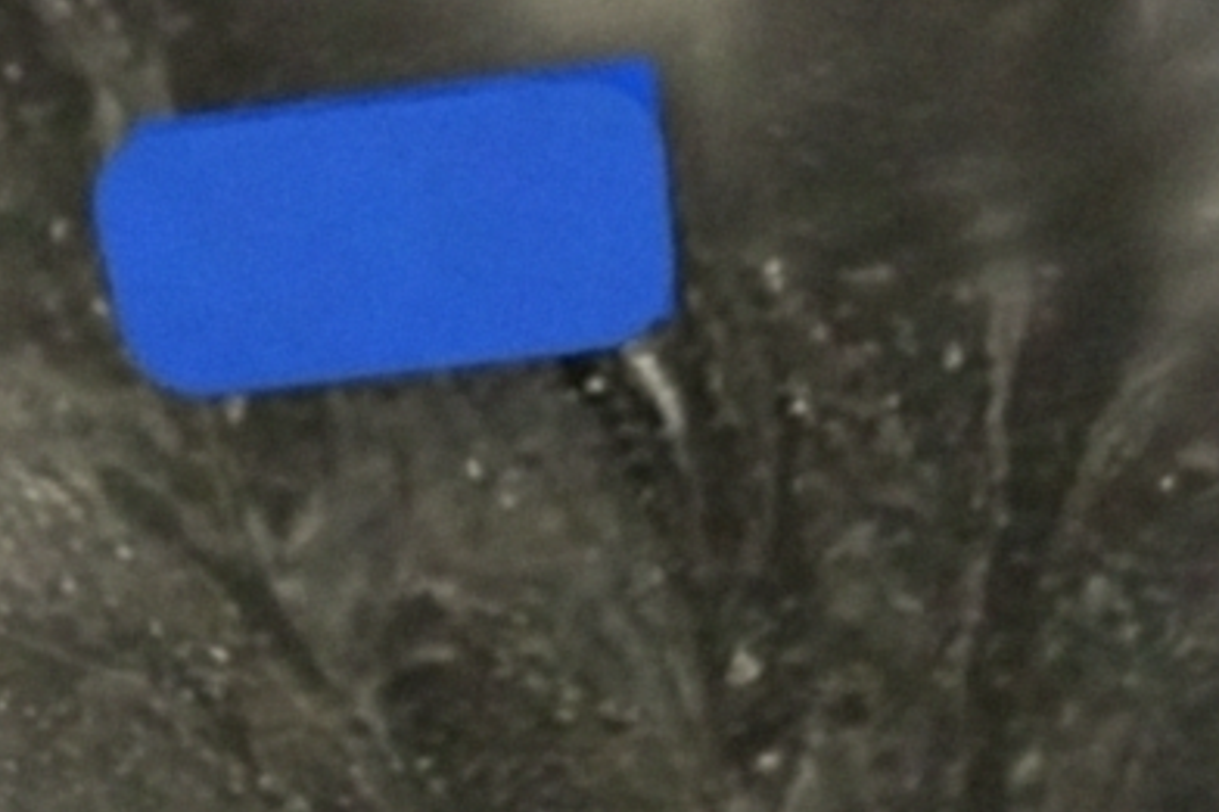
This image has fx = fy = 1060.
camera to the small blue block located at (209,306) distance pls
Measure in millimetres. Just the number.

113

Tell me how long the small blue block located at (209,306) is, end to end. Measure in millimetres. Just the number.

59

